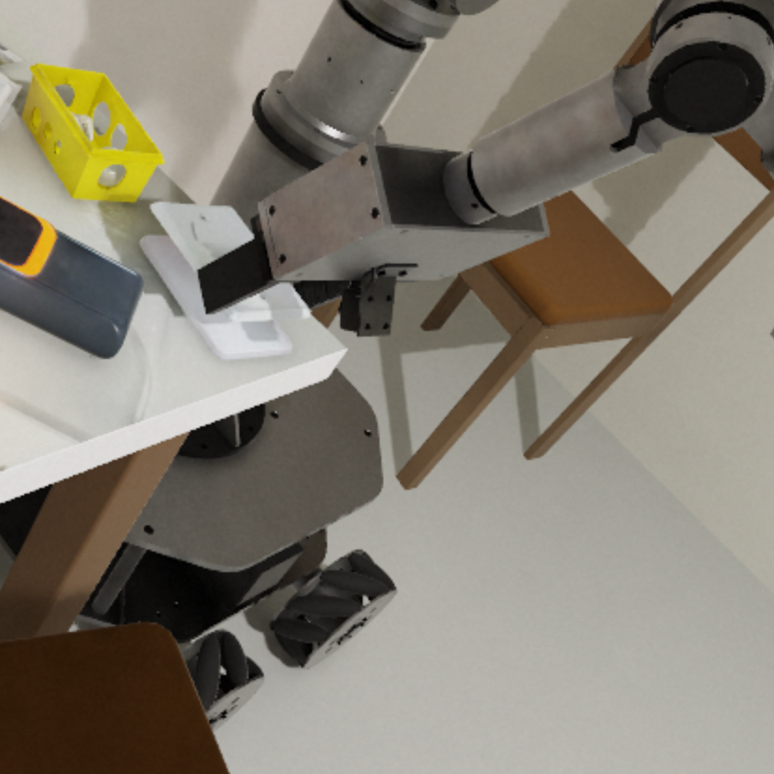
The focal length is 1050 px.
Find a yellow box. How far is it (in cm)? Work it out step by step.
Position in the image: (83, 169)
Edges: (36, 63), (135, 201)
Apparent size = √((135 - 36)² + (201 - 63)²) = 170 px
Real size ≈ 11.3 cm
Depth = focal length × real size / apparent size = 1050 × 11.3 / 170 = 69.8 cm
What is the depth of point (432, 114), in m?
2.50
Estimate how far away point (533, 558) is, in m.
1.97
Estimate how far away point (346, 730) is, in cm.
150.2
